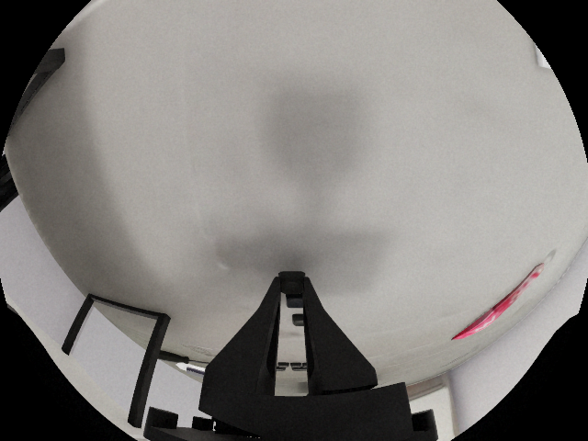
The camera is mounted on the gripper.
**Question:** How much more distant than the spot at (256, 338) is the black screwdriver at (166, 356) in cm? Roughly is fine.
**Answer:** 23

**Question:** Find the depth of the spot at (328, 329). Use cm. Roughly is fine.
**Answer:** 8

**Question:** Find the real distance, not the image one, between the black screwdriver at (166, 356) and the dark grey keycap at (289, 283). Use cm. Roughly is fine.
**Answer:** 40

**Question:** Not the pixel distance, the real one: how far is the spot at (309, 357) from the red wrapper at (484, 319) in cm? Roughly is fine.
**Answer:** 38

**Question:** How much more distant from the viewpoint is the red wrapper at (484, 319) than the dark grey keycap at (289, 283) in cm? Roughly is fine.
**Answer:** 11

